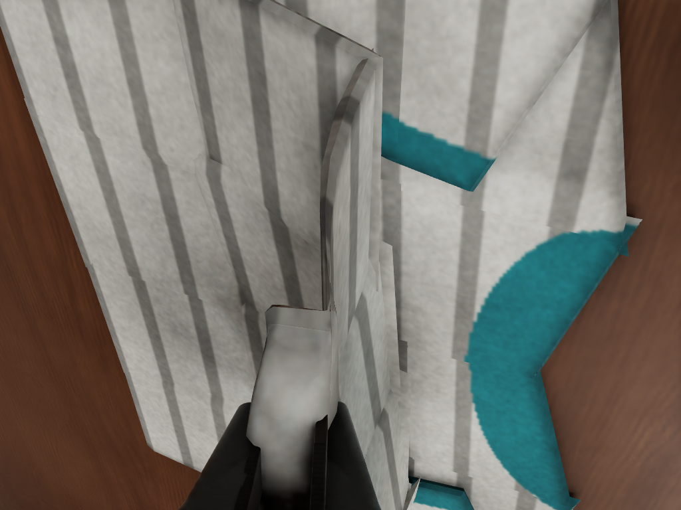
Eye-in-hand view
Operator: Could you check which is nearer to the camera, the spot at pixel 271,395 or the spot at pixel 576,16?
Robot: the spot at pixel 271,395
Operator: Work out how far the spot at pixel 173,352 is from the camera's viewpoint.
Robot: about 34.5 centimetres
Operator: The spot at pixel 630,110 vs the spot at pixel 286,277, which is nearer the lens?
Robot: the spot at pixel 630,110
